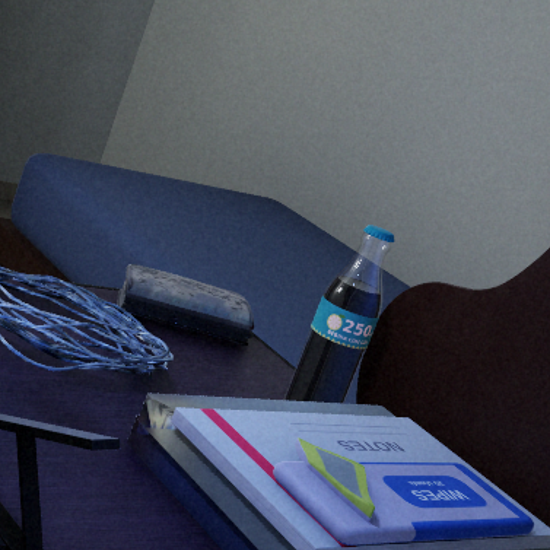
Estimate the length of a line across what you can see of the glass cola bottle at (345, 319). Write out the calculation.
Real size ≈ 5.4 cm
Opposite edges: (318, 308), (373, 330)
Size in the image = √((373 - 318)² + (330 - 308)²) = 59 px
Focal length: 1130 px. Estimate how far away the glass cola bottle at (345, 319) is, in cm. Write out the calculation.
Depth = focal length · real size / size in the image = 1130 · 5.4 / 59 = 103.4 cm
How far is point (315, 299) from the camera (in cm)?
247.1
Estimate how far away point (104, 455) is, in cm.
84.6
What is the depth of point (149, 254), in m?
2.397
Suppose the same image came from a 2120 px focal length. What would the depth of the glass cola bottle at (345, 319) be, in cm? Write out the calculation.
Depth = focal length · real size / size in the image = 2120 · 5.4 / 59 = 194.0 cm
